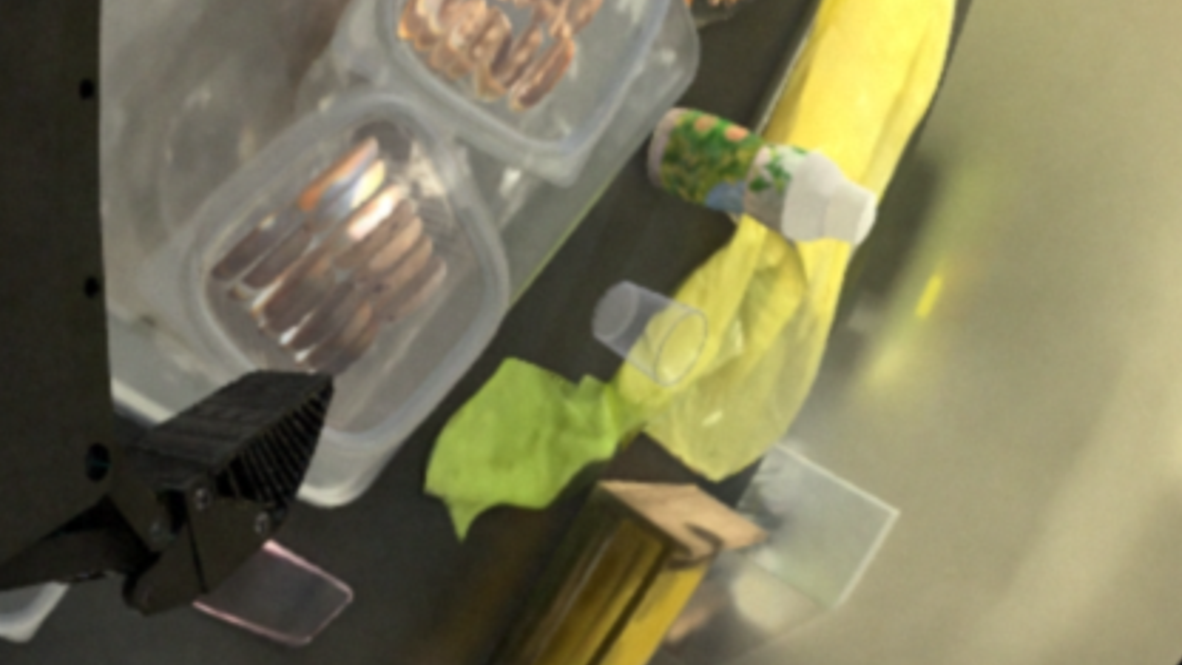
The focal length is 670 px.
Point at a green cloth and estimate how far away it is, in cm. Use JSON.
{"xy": [558, 427], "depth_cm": 59.9}
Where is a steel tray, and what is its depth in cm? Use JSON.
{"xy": [802, 35], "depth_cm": 69.4}
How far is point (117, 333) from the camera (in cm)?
21.5
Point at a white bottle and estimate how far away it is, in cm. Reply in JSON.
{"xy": [740, 157], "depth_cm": 53.3}
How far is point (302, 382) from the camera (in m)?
0.163
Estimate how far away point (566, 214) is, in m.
0.369
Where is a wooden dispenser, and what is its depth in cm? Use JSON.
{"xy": [703, 524], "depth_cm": 77.5}
